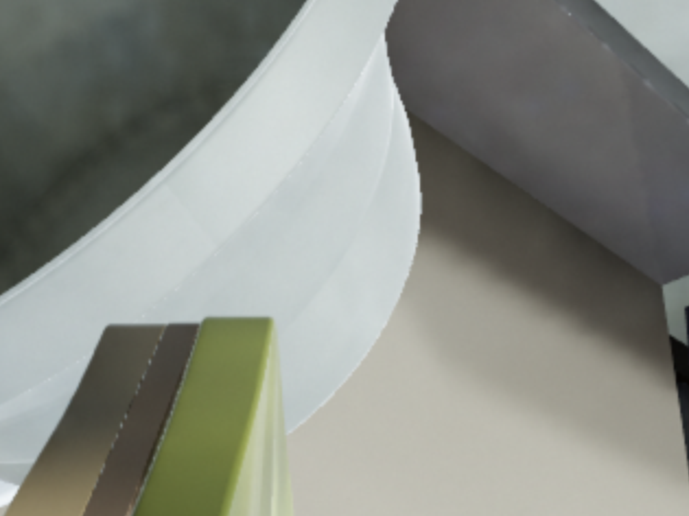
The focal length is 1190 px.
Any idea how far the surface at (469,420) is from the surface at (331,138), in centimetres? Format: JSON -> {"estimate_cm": 33.1}
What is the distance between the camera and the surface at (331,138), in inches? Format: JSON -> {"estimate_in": 9.3}
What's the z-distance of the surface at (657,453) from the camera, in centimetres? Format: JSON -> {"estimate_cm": 67.1}
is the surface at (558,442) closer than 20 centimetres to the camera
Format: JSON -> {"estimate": false}
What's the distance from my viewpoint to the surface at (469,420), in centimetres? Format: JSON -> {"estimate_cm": 54.7}
